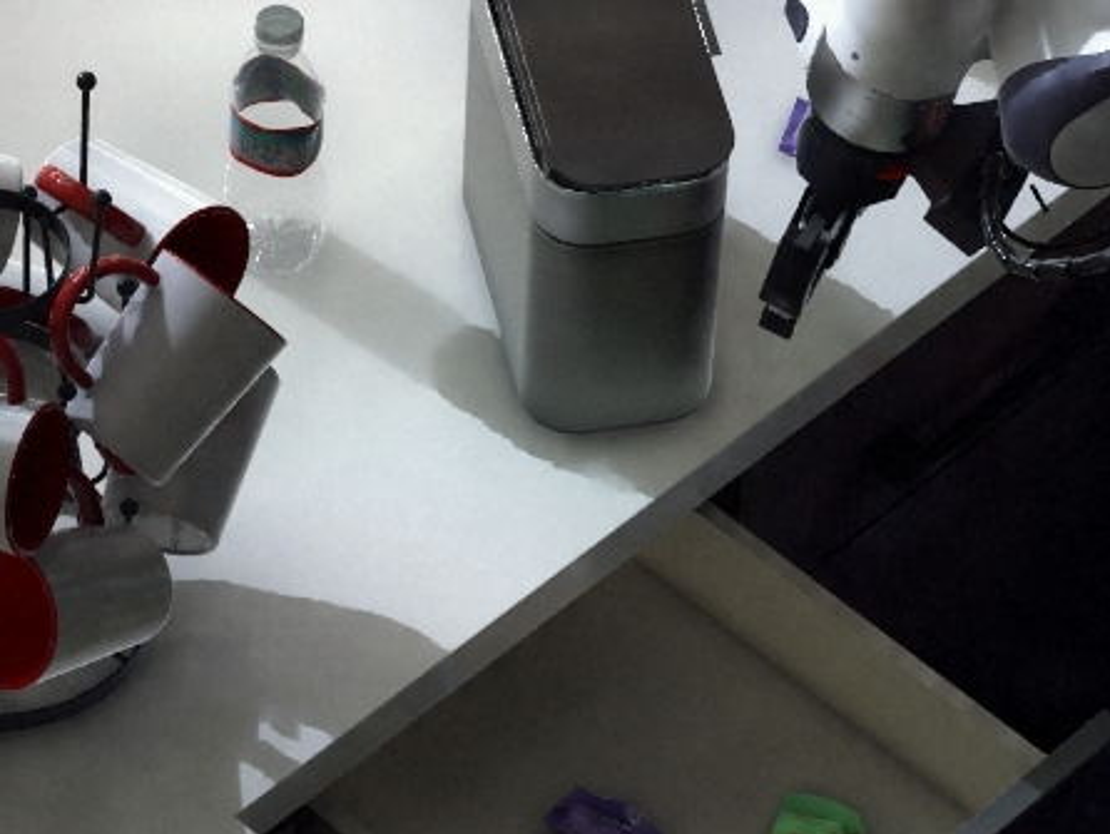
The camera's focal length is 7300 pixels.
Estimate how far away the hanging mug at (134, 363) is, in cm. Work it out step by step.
Physical span ≈ 11.0 cm
Endpoints: (81, 428), (206, 278)
Span in the image = sqrt((206 - 81)^2 + (428 - 278)^2) = 195 px
Depth = focal length * physical span / span in the image = 7300 * 11.0 / 195 = 411.8 cm
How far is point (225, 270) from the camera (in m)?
4.253
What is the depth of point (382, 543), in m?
4.440
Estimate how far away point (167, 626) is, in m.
4.385
